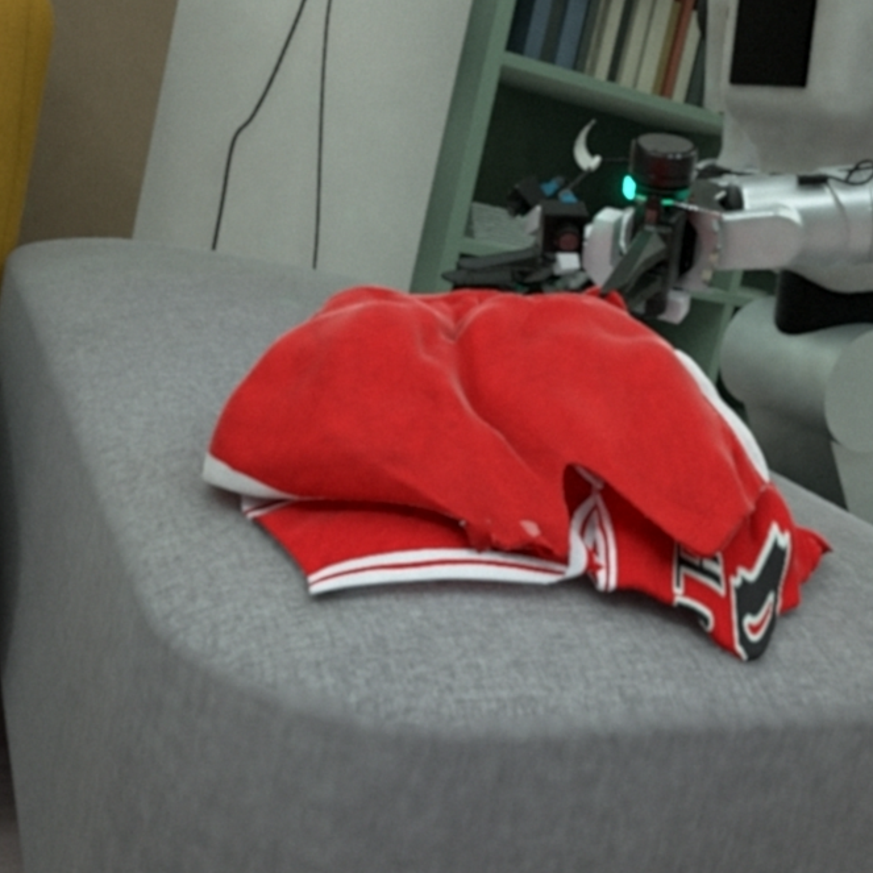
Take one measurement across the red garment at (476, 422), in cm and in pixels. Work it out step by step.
Physical size ≈ 27.4 cm
Edges: (216, 422), (742, 422)
Apparent size = 742 − 216 = 526 px
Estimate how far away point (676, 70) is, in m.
2.238
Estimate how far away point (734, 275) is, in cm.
227.1
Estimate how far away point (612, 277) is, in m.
0.716
